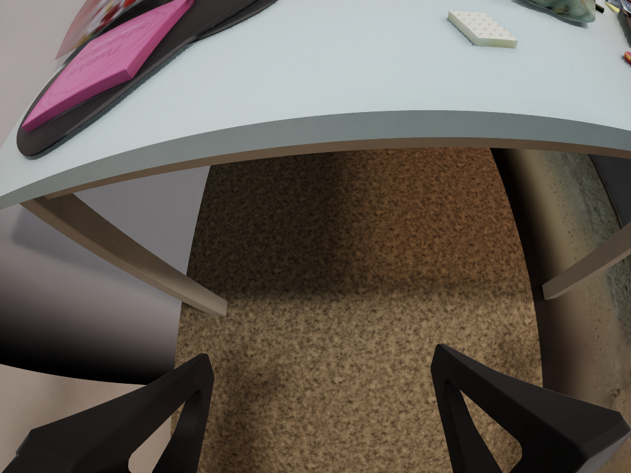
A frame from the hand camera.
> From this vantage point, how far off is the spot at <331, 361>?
Approximately 0.778 m.
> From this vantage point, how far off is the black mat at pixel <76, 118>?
Approximately 0.190 m.
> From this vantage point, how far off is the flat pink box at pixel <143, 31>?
Approximately 0.225 m.
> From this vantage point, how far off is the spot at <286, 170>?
Approximately 1.092 m.
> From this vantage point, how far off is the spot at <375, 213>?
Approximately 0.958 m.
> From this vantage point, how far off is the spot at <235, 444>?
Approximately 0.698 m.
